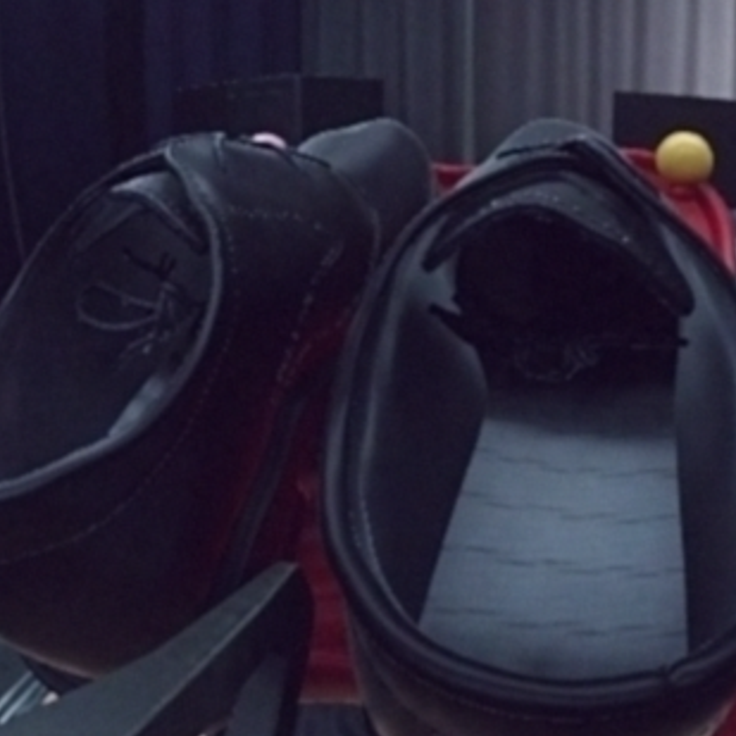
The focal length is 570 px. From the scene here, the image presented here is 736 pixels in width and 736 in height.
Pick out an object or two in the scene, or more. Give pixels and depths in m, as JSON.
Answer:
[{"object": "black leather shoe", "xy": [644, 453], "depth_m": 0.141}]

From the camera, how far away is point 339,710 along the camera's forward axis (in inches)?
12.20

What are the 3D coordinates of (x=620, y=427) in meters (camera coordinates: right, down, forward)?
(0.072, 0.019, 0.152)

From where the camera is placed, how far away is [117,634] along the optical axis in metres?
0.105

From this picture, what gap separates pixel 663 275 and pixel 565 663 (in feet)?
0.270

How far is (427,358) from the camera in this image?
0.144 metres

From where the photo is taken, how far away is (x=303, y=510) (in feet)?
0.589

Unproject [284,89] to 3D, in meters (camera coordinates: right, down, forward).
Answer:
(-0.250, -0.710, 1.358)

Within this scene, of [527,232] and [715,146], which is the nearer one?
[527,232]

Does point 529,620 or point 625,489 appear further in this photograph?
point 625,489

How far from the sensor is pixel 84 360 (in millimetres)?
173

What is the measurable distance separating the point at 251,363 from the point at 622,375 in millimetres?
117

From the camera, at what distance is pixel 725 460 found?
10.4cm

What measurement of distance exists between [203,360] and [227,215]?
0.036 meters

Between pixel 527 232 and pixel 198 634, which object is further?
pixel 527 232

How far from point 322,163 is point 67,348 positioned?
4.09 inches

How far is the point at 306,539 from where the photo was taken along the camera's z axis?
181 millimetres

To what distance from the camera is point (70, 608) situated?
0.097 metres
